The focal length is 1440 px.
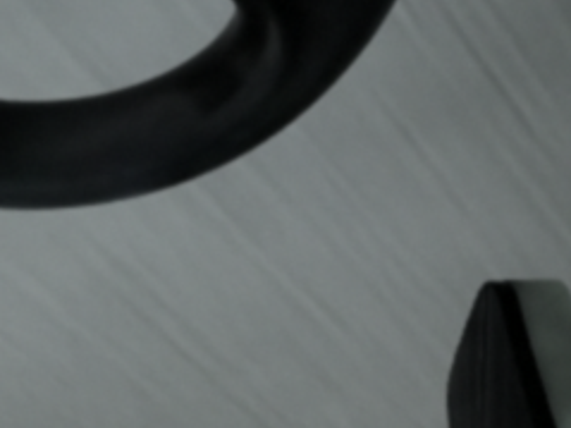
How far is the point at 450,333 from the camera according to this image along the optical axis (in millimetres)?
365

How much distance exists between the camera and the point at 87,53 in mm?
286

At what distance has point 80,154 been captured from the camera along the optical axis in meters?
0.154

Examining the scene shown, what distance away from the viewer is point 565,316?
0.428ft

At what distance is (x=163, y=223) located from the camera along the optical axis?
32.4 cm

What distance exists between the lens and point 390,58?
29.7 cm

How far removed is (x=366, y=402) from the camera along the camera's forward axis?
38.2 cm

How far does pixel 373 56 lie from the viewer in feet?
0.971

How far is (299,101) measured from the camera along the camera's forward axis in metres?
0.153

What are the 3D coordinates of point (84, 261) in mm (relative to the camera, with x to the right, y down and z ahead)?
(-46, 11, 331)

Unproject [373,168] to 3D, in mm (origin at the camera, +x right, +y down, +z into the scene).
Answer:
(19, -10, 320)
